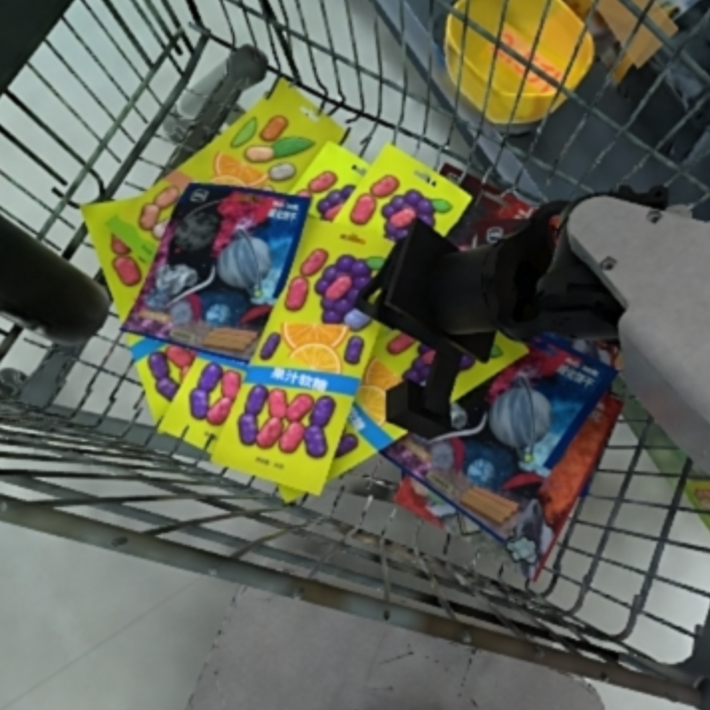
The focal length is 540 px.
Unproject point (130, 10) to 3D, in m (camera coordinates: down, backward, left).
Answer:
(-0.628, -1.133, 0.397)

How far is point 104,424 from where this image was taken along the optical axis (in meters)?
0.779

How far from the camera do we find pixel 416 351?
47.2 cm

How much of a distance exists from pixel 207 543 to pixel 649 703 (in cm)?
81.1

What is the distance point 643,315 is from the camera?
0.224 metres

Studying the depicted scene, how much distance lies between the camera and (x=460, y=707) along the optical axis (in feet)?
2.051

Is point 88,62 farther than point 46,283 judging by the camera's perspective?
Yes

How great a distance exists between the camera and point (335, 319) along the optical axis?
0.469m

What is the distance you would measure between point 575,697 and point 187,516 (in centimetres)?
64.2

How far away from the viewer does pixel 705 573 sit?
35.16 inches

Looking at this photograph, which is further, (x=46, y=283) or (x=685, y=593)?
(x=685, y=593)

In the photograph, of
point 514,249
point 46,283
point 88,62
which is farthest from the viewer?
point 88,62

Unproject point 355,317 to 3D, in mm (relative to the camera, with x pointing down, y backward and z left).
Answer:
(-27, -468, -7)

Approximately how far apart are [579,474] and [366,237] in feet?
0.897

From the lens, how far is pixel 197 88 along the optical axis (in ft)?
2.467

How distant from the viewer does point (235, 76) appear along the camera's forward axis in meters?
0.612

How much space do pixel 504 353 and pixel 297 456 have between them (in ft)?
0.619

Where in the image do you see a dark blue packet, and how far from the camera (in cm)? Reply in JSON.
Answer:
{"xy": [177, 303], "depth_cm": 50.6}
